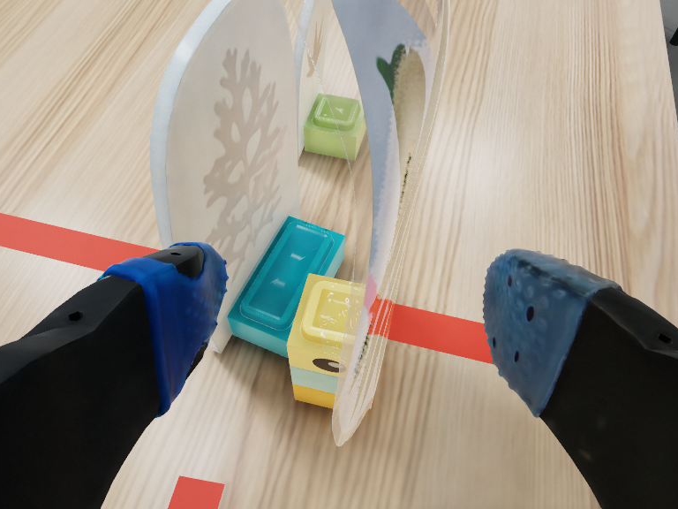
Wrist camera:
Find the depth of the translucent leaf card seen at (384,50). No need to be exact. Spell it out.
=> Eight centimetres.
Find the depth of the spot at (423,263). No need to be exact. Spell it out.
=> Twenty-eight centimetres.
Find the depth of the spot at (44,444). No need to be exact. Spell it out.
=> Seven centimetres.
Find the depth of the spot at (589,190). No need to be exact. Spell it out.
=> Thirty-one centimetres.
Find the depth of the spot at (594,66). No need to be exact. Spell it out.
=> Thirty-eight centimetres.
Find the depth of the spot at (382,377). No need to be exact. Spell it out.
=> Twenty-five centimetres.
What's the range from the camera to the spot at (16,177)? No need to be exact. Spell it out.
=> Thirty-one centimetres.
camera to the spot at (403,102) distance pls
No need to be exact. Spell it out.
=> Nine centimetres.
